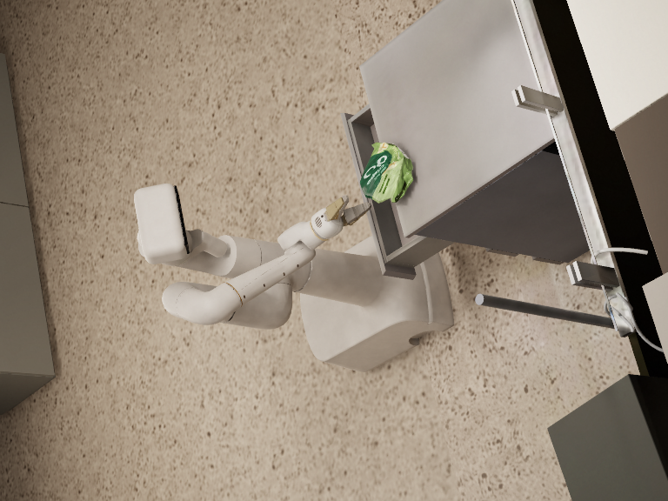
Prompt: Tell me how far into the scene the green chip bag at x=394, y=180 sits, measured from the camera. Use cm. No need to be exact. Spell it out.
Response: Four hundred forty-six centimetres.

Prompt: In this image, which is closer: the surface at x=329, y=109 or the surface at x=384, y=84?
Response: The surface at x=384, y=84.

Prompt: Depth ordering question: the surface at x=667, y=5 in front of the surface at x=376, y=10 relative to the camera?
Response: Yes.

